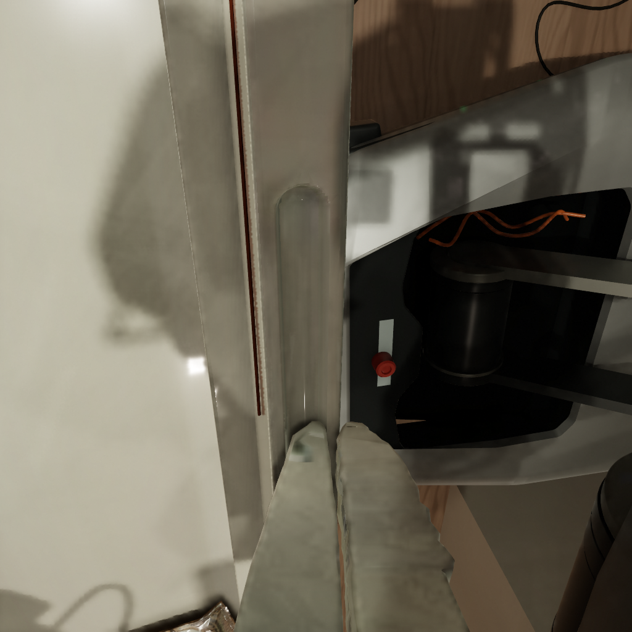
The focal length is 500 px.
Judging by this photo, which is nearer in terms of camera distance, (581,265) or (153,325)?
(153,325)

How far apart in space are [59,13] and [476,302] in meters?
0.464

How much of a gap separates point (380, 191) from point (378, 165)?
23 millimetres

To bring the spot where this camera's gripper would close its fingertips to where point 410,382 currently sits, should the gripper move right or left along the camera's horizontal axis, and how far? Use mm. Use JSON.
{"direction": "right", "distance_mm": 107}

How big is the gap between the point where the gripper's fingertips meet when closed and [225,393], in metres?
0.067

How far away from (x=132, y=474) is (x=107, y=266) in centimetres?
17.5

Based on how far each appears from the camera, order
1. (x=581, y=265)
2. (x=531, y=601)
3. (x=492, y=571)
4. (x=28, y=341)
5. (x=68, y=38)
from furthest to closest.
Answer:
(x=492, y=571) > (x=531, y=601) > (x=581, y=265) > (x=28, y=341) > (x=68, y=38)

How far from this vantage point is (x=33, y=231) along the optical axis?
27.9 centimetres

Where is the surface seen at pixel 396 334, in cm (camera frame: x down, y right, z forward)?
(2.1, 8.9, 54.6)

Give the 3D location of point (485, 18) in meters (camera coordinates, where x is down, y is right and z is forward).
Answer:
(-0.385, 0.220, 0.643)

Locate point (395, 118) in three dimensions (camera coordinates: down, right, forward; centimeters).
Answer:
(-27.3, 11.0, 68.5)

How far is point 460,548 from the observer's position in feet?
3.565

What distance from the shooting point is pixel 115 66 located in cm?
24.7

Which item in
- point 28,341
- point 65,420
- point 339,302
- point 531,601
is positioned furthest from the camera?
point 531,601

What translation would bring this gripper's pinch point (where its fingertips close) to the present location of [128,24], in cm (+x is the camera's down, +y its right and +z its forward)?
(-17.2, -9.5, 11.6)

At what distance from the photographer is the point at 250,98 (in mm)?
80

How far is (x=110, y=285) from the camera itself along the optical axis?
30.3cm

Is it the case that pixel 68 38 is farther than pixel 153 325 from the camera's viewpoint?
No

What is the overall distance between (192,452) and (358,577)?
32.7cm

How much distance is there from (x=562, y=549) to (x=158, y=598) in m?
0.807

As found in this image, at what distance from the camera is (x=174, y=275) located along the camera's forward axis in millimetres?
308

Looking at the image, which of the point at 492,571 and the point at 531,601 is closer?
the point at 531,601

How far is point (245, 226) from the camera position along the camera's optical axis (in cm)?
11.1

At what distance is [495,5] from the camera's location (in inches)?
25.08

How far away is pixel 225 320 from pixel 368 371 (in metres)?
0.416

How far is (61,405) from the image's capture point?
339mm

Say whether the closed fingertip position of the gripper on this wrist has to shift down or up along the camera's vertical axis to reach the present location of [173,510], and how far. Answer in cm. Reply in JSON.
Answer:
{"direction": "down", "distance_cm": 13.0}
